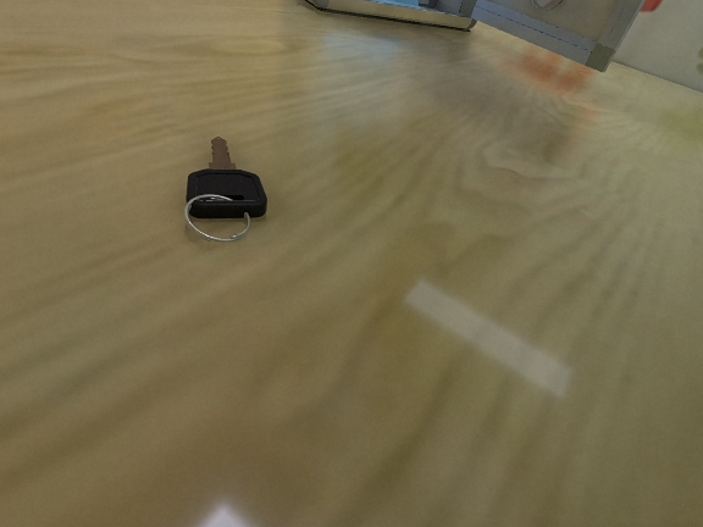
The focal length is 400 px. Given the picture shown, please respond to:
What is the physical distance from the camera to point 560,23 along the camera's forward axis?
347mm

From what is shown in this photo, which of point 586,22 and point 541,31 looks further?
point 541,31

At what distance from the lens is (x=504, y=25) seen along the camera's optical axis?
0.385m

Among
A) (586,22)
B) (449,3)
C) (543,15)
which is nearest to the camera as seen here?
(586,22)

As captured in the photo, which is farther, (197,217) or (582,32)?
(582,32)

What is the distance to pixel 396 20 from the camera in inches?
15.20

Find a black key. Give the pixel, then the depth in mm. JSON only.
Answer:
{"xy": [226, 183], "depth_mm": 120}

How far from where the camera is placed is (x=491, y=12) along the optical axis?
0.392 meters

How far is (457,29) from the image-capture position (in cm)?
42.4

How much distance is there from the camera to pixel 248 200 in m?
0.115

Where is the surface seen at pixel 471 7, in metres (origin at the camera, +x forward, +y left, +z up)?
(0.407, -0.124, 0.265)

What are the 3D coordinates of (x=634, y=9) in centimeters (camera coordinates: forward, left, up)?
(30.0, -22.1, 20.0)

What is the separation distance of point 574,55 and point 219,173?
359 mm

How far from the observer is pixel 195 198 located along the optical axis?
0.364ft

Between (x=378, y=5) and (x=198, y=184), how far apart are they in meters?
0.336

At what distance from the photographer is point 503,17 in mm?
384

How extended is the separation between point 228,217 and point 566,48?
370 millimetres

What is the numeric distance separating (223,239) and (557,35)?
38.3 cm
